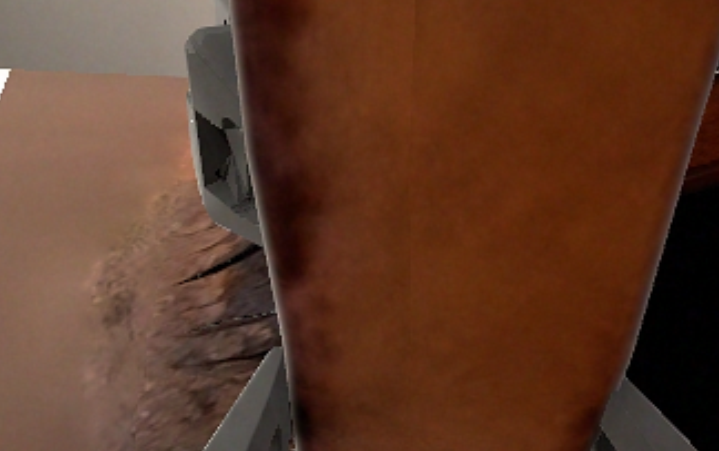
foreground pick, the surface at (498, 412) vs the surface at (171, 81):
the surface at (498, 412)
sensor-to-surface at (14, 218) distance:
70.2 cm
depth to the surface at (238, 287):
62.5 cm
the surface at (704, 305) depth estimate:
28.3 cm
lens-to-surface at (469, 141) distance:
7.2 cm
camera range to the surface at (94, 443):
50.1 cm
